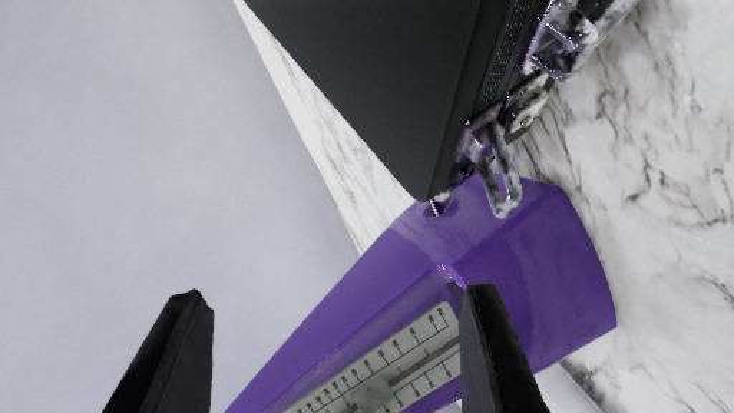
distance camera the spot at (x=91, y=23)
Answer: 21.2 in
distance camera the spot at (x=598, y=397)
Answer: 14.7 in
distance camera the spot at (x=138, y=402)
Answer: 3.5 in
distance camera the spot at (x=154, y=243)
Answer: 25.3 in
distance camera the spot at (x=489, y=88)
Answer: 7.1 in
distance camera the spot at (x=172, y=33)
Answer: 22.7 in
